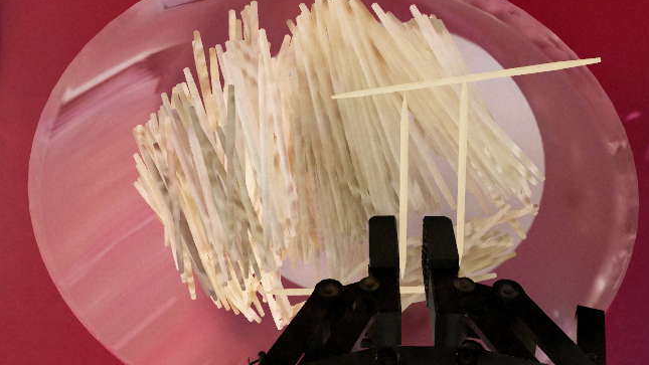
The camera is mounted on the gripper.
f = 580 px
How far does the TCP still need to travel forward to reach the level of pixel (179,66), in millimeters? It's 7 mm.
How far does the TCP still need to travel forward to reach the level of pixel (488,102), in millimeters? It's 8 mm.
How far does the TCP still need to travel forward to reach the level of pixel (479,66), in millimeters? It's 8 mm.
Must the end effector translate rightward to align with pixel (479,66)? yes
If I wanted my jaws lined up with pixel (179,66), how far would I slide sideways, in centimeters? Looks like 6.4 cm left.
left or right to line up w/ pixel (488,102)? Right, that's it.
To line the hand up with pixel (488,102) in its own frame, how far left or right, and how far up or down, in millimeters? Move 19 mm right and 42 mm up.
